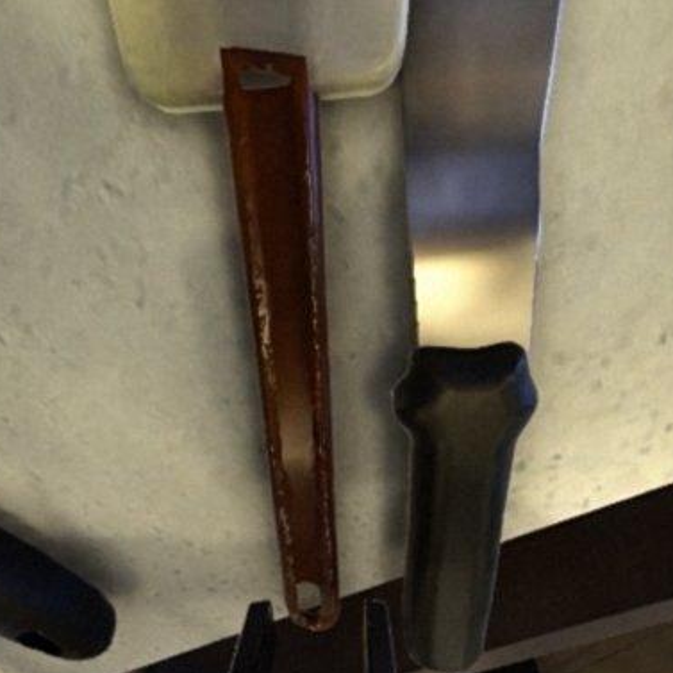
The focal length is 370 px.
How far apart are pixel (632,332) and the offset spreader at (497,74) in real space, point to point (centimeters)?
6.8 centimeters
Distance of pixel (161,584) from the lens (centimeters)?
12.4 centimeters
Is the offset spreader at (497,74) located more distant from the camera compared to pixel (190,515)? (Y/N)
N
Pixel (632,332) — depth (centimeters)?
9.7 centimeters
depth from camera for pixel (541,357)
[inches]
3.9 inches
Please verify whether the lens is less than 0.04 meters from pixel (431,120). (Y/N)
N
